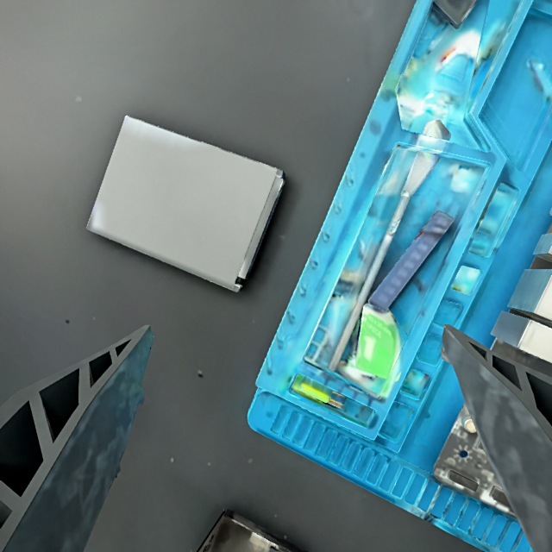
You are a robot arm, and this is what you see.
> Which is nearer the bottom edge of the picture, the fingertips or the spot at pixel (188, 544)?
the spot at pixel (188, 544)
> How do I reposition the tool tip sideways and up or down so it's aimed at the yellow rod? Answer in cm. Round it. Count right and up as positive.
+1, -8
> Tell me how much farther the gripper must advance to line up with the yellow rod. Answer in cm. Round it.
8
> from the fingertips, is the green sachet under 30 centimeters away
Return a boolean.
true
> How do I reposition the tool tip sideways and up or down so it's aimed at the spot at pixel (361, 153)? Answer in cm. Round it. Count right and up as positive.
+4, +3
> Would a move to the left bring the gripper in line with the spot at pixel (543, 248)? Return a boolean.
false
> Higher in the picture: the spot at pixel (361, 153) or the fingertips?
the spot at pixel (361, 153)
